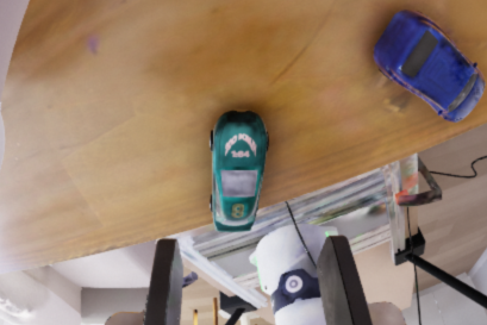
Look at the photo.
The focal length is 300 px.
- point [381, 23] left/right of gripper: right
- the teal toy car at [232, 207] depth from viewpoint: 13.3 cm
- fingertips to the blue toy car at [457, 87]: 10.5 cm
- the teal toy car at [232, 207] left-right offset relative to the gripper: 0.6 cm left
